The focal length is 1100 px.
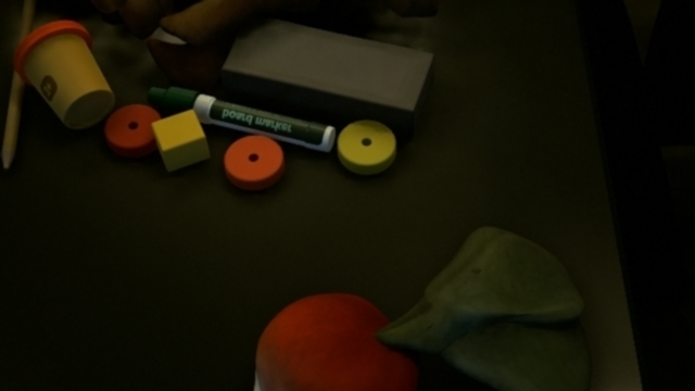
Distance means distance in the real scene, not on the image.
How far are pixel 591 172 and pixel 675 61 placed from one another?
28.70 inches

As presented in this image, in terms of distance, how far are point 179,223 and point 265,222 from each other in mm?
52

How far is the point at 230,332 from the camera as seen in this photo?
2.031 ft

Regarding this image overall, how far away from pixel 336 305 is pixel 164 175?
0.17 meters

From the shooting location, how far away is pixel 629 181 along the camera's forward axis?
55.93 inches

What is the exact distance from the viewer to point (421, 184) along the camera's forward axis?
2.211 ft

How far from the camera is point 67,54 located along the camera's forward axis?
2.261 ft

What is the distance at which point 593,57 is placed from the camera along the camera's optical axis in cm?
154.7

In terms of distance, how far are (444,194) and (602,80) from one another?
3.002 ft

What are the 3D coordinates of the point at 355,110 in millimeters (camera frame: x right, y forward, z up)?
(5, 688, 53)

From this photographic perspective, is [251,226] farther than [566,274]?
Yes

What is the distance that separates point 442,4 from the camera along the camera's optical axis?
76.2 centimetres

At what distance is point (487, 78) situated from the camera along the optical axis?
72.1cm

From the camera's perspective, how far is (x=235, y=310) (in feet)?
2.06

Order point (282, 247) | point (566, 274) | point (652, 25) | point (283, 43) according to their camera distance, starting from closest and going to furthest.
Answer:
1. point (566, 274)
2. point (282, 247)
3. point (283, 43)
4. point (652, 25)

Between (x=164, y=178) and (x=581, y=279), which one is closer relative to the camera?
(x=581, y=279)

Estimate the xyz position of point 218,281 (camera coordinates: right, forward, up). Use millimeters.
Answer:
(-75, 639, -50)
